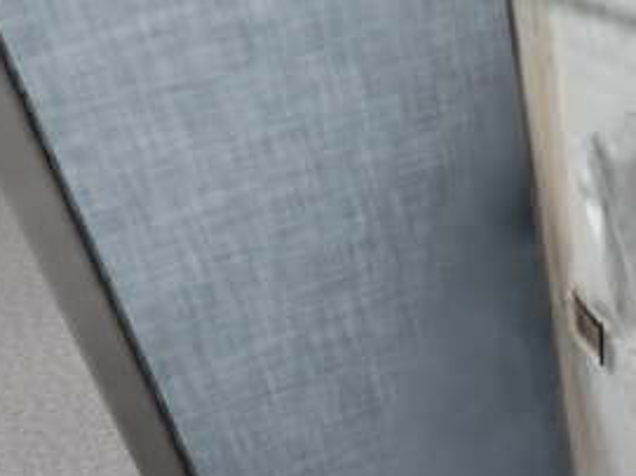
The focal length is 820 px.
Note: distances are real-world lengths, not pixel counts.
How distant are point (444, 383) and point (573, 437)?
3.90 inches

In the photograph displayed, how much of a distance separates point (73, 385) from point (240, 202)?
3.511 ft

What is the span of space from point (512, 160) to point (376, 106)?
2.38 inches

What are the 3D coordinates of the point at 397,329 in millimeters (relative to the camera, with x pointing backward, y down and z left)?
(-341, 38, -34)

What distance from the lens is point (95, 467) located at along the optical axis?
1.097 meters

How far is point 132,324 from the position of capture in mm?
319

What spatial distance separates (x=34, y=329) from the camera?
150.4cm

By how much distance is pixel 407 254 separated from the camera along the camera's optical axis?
1.078 feet

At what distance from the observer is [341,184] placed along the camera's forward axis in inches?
12.30

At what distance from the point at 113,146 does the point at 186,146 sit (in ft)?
0.077

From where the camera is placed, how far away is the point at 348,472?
365mm

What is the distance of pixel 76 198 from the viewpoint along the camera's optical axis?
298 mm

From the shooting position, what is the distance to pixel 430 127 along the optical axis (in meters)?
0.310

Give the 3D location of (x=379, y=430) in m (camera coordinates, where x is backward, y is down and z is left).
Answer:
(-0.359, 0.085, -0.027)

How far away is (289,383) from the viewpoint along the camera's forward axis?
13.44 inches

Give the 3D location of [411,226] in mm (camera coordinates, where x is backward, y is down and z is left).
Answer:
(-324, -4, -38)
